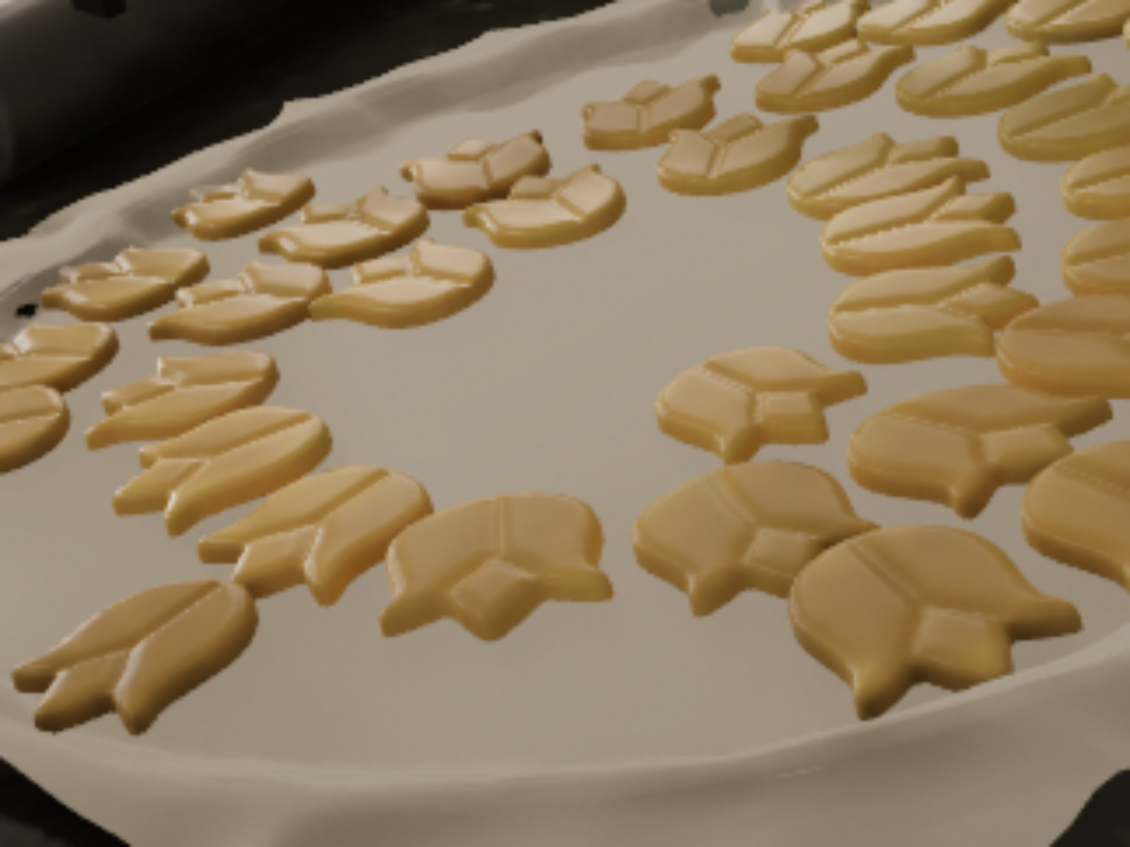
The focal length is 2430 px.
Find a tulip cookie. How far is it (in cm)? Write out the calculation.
Pixel: (222, 211)
Endpoints: (188, 232), (303, 175)
Size in pixels = sqrt((303 - 188)^2 + (232 - 175)^2) = 128 px
Real size ≈ 3.6 cm
Depth = focal length * real size / size in pixels = 2430 * 3.6 / 128 = 68.3 cm
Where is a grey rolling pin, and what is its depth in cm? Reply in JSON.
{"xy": [64, 57], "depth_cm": 75.8}
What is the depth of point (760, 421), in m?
0.48
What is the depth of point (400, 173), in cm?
66.9
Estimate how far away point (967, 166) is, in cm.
57.9
